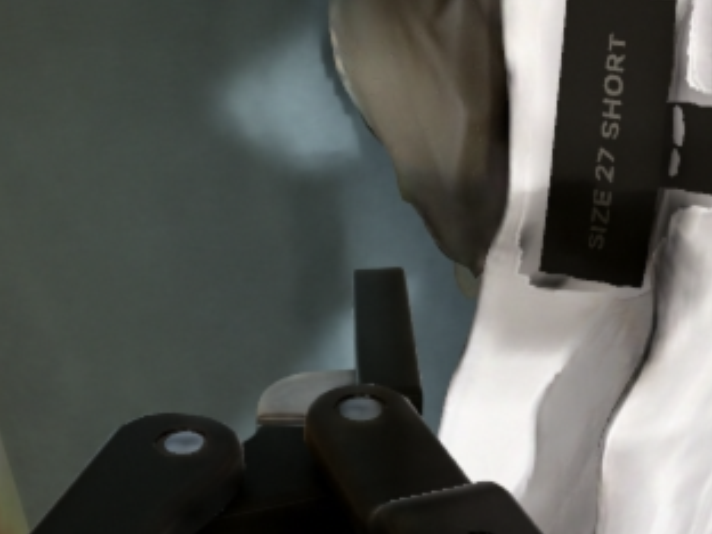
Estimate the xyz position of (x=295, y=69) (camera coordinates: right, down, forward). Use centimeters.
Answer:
(-1.3, -4.3, 25.5)

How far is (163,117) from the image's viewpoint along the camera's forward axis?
9.98 inches

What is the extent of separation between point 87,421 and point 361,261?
78 millimetres

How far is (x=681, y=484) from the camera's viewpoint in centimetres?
24.5

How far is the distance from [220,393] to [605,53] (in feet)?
0.41

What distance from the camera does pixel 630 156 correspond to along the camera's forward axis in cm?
22.0

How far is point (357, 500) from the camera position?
4.27 inches

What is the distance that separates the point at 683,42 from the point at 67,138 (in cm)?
12.6

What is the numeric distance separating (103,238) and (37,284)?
1.9 centimetres

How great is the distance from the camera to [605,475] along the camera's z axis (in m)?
0.23

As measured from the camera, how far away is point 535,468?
0.27 m

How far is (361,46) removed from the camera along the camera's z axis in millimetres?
236

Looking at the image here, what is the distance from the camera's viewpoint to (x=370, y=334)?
146 millimetres

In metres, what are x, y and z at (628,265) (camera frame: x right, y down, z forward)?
(0.054, 0.000, 0.233)

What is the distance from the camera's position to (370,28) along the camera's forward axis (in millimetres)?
234

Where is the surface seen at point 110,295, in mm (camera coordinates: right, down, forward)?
(-56, 7, 268)

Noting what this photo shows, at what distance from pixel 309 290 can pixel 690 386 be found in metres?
0.09
